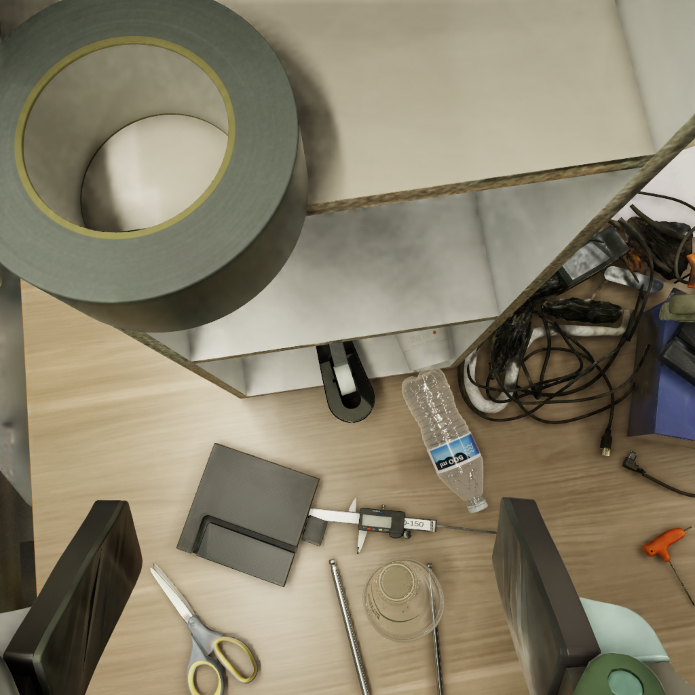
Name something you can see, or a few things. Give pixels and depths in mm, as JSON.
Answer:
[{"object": "water bottle", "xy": [453, 458], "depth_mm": 788}, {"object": "clear plastic cup", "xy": [394, 612], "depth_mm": 781}, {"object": "black square block", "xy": [260, 508], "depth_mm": 817}, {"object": "dark grey tape roll", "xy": [148, 276], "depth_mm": 211}]

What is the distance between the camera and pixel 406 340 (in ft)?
2.649

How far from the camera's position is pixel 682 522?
0.831 m

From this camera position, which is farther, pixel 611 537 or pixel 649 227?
pixel 649 227

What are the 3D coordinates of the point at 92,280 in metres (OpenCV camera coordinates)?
(-0.089, -0.023, 0.211)

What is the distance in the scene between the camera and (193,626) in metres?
0.802

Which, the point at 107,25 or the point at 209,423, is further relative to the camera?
the point at 209,423

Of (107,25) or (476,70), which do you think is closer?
(107,25)

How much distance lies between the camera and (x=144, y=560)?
829 millimetres

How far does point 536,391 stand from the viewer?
82.6 cm

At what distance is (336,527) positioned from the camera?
2.739 feet

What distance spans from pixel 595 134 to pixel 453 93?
0.067 m

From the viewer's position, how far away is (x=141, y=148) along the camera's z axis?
27.3 cm

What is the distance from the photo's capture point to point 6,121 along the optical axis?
223 millimetres

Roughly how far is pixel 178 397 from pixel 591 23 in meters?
0.723

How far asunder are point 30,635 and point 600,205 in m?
0.323

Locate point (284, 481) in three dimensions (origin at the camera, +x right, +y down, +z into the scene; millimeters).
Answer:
(-85, 182, 822)

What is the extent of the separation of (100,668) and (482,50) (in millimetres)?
862
